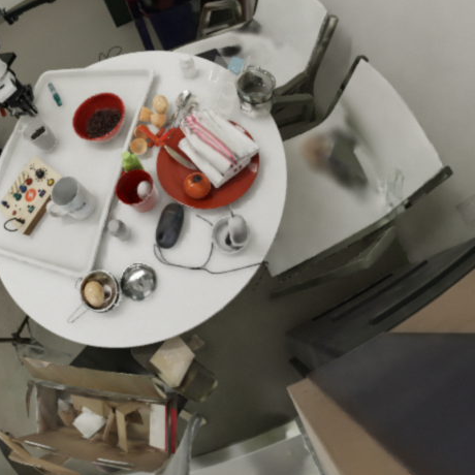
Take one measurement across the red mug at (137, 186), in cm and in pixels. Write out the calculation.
Real span ≈ 10.2 cm
Edges: (137, 169), (137, 211)
Span in the image = 211 − 169 = 42 px
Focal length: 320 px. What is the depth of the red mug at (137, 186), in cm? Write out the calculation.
Depth = focal length × real span / span in the image = 320 × 10.2 / 42 = 77.7 cm
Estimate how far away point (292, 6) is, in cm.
105.3
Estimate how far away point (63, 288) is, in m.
0.78
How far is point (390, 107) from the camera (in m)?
0.80
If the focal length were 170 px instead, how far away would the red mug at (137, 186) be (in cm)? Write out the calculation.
Depth = focal length × real span / span in the image = 170 × 10.2 / 42 = 41.3 cm
